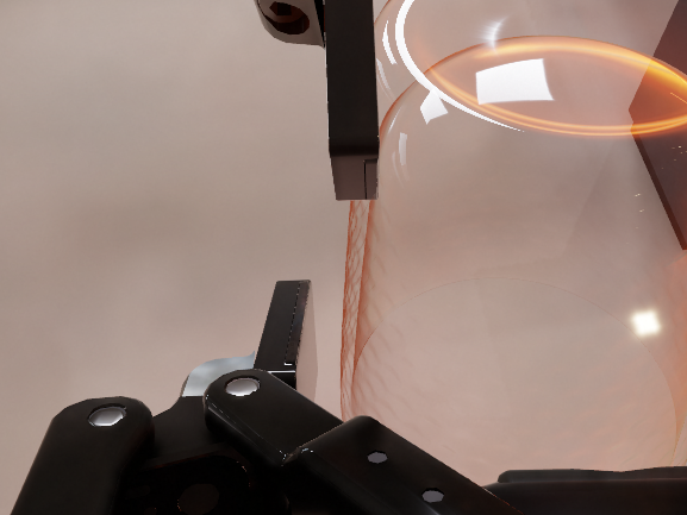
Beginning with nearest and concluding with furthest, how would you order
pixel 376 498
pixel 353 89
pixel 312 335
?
1. pixel 376 498
2. pixel 353 89
3. pixel 312 335

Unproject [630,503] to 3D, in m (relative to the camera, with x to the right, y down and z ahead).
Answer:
(0.033, 0.029, 0.091)

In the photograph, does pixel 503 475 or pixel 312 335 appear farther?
pixel 312 335

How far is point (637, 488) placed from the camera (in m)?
0.094

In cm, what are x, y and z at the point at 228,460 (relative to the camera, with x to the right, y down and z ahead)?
(-1.6, 2.9, 11.1)

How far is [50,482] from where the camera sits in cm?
9.6

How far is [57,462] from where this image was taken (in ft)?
0.327

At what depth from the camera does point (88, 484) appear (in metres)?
0.095

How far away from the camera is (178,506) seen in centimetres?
11.1

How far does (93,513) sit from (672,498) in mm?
67

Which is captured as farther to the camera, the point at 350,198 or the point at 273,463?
the point at 350,198

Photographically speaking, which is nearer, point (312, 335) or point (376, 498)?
point (376, 498)

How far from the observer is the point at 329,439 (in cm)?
9.5

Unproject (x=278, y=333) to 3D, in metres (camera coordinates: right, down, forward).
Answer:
(-0.011, 0.013, 0.134)

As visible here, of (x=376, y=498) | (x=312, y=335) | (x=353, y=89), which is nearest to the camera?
(x=376, y=498)

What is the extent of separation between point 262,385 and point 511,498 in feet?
0.129

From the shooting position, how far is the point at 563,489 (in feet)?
0.309

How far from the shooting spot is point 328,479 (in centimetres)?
9.0

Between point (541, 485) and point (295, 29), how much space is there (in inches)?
3.03

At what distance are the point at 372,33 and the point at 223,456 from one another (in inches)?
2.44

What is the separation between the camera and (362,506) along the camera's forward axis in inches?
3.35

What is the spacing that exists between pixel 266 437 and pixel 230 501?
17 millimetres
